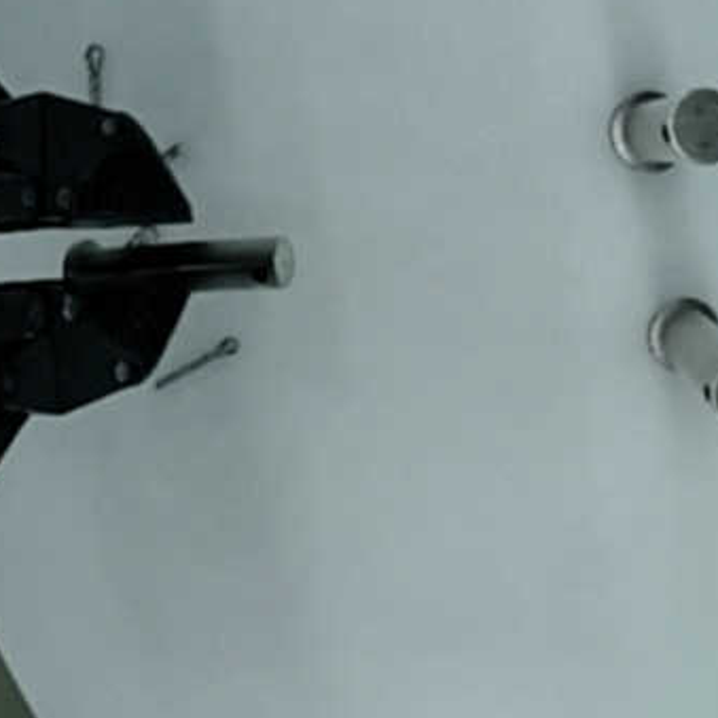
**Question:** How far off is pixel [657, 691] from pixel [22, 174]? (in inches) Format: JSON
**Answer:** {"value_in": 12.0}

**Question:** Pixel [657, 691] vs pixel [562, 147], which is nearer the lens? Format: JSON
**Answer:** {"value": "pixel [562, 147]"}

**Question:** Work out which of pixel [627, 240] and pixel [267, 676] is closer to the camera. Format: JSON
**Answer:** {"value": "pixel [627, 240]"}

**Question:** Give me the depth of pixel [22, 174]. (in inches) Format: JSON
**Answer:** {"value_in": 4.7}

